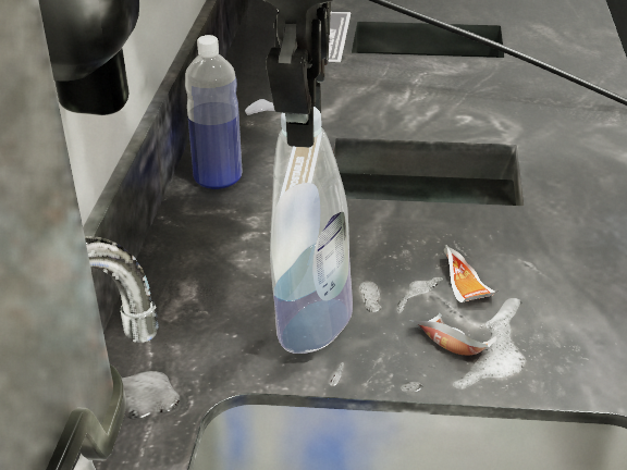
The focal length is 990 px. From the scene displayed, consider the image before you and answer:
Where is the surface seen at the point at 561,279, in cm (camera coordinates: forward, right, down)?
(101.8, 25.7, 4.6)

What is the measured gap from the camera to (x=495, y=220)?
3.646ft

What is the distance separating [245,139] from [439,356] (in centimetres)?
47.3

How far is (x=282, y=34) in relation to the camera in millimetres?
728

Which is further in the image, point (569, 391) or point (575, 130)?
point (575, 130)

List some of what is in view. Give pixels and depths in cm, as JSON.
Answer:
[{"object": "red orange sauce packet", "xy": [472, 287], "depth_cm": 99.7}, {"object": "clear soap bottle", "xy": [302, 296], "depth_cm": 86.9}, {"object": "tap spout", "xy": [121, 266], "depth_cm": 60.4}, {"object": "blue liquid bottle", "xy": [209, 139], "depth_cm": 113.5}]

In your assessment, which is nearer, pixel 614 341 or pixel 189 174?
pixel 614 341

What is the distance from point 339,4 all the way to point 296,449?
3.089ft

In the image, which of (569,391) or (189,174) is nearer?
(569,391)

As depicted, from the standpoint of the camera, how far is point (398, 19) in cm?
160.3

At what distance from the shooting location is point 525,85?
139.4 centimetres

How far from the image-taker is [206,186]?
1.174m

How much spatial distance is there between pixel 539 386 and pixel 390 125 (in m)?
0.512

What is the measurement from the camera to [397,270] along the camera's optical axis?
103.7 centimetres

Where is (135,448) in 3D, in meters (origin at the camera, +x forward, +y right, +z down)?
(0.838, -0.150, 0.180)

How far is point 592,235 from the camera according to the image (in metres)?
1.082

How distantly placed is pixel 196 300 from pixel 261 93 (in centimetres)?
47.1

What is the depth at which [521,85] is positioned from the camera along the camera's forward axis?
139.4 centimetres
